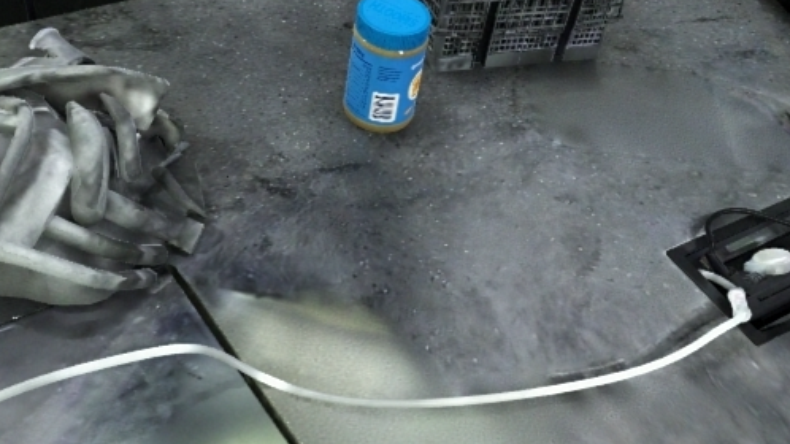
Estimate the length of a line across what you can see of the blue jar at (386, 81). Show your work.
Physical size ≈ 7.3 cm
Edge pixels: (347, 74), (418, 88)
Apparent size = √((418 − 347)² + (88 − 74)²) = 72 px
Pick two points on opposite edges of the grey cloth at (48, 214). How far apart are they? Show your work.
Physical size ≈ 22.1 cm
Edge pixels: (9, 65), (72, 304)
Apparent size = √((72 − 9)² + (304 − 65)²) = 247 px
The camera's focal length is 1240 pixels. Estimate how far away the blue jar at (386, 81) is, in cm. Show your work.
Distance = focal length × physical size / apparent size = 1240 × 7.3 / 72 = 125.7 cm
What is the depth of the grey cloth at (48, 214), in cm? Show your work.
Distance = focal length × physical size / apparent size = 1240 × 22.1 / 247 = 110.9 cm
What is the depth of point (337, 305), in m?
1.108
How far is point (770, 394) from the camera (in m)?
1.137
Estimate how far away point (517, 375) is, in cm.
109.4
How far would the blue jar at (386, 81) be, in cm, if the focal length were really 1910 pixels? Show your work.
Distance = focal length × physical size / apparent size = 1910 × 7.3 / 72 = 193.7 cm
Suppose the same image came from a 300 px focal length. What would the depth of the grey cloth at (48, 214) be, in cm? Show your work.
Distance = focal length × physical size / apparent size = 300 × 22.1 / 247 = 26.8 cm
